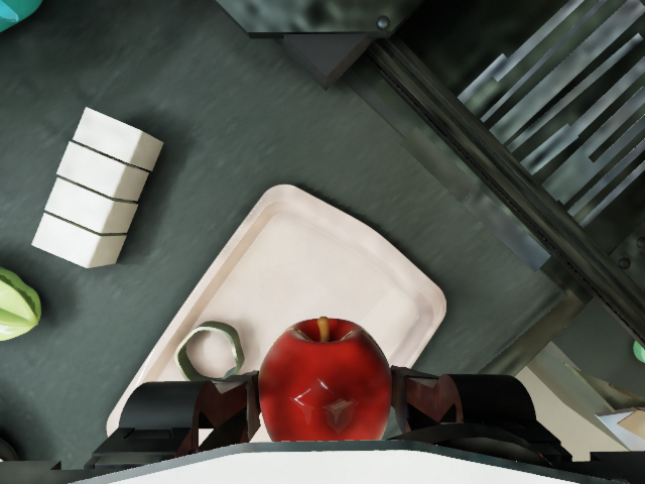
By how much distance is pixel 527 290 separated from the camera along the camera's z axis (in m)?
0.300

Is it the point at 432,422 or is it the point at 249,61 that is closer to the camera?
the point at 432,422

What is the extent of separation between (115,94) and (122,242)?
103mm

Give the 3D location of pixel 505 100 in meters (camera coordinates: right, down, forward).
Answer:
(0.128, -0.099, 0.296)

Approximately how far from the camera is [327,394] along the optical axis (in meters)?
0.144

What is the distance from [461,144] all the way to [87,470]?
10.25 inches

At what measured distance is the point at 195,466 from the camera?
7.0cm

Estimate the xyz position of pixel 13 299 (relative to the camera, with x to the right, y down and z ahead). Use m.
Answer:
(-0.194, 0.036, 0.267)

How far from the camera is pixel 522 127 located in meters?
0.297

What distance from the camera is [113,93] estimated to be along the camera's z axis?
294 millimetres

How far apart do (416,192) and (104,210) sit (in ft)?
0.669

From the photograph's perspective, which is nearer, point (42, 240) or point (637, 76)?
point (42, 240)

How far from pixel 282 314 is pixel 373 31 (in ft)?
0.623

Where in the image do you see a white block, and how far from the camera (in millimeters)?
[116,175], 259 millimeters

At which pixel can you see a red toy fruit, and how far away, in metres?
(317, 334), 0.175 metres

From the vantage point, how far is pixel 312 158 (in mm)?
296

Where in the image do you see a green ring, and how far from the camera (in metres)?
[183, 364], 0.286 metres

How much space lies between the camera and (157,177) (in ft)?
0.972

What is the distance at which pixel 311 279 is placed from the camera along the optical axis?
11.71 inches
